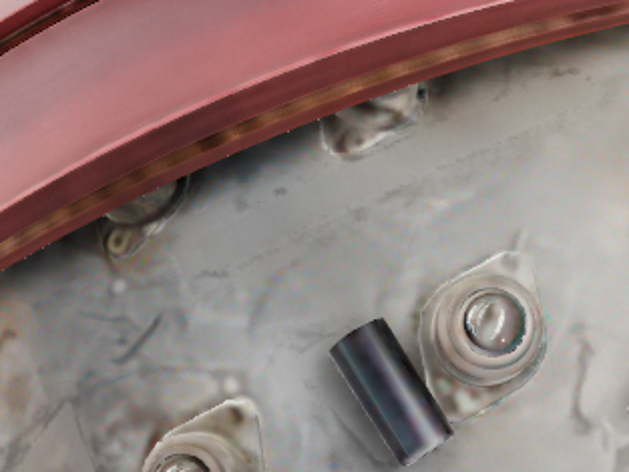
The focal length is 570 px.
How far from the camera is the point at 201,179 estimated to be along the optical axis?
0.160m

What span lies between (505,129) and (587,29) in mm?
38

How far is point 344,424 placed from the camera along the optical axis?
13.0 cm

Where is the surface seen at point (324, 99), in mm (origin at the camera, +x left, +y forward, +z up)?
(-2, 136, 33)

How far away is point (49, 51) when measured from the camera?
0.136 meters

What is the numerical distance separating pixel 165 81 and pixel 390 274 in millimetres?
72

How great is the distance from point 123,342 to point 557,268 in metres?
0.116

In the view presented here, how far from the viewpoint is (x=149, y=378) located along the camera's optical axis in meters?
0.141

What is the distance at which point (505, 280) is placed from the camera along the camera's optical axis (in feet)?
0.407

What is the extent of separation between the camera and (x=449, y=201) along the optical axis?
147 millimetres

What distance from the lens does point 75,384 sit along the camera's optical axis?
5.66 inches

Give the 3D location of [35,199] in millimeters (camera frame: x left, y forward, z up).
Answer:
(65, 122, 10)

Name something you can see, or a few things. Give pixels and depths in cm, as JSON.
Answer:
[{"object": "black marker cap", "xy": [364, 362], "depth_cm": 12.0}]

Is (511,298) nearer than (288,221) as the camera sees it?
Yes

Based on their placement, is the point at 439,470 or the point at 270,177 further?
the point at 270,177

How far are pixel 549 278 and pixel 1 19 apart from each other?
0.527 ft

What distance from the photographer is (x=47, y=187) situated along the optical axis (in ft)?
0.397

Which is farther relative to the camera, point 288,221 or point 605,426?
point 288,221
